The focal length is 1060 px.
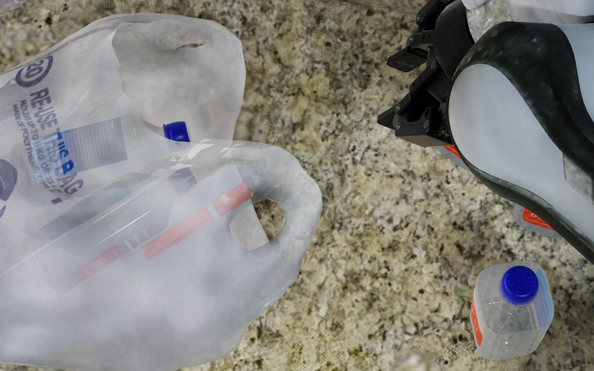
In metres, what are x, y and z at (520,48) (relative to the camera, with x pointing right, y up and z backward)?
(0.122, 0.075, -0.582)

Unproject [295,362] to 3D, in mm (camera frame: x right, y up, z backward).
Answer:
(-1, -174, -1044)

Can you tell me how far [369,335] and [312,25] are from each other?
351 mm

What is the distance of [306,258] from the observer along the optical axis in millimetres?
1078

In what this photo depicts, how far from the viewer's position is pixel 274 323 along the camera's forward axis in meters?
1.06

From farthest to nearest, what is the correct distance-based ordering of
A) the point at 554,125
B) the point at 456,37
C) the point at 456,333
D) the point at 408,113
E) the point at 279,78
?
the point at 279,78, the point at 456,333, the point at 408,113, the point at 456,37, the point at 554,125

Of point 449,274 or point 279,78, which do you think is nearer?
point 449,274

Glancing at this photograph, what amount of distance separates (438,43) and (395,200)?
1.078 ft

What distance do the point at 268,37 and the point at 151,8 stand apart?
14.1 cm

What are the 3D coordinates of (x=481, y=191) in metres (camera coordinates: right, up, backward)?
(0.188, -0.006, -1.082)

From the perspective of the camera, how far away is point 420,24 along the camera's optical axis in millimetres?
880

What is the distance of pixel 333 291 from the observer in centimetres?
106.3

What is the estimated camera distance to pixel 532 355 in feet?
3.35

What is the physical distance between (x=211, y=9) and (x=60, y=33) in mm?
174

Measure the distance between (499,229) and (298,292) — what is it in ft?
0.70

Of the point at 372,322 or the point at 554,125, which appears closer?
the point at 554,125

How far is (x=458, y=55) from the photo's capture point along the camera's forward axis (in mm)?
766

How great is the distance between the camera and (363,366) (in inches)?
40.75

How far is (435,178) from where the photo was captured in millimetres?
1092

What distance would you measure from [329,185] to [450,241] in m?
0.14

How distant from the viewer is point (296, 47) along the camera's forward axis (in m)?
1.16

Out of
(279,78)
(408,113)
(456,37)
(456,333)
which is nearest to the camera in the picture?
(456,37)

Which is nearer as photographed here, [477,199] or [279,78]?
[477,199]
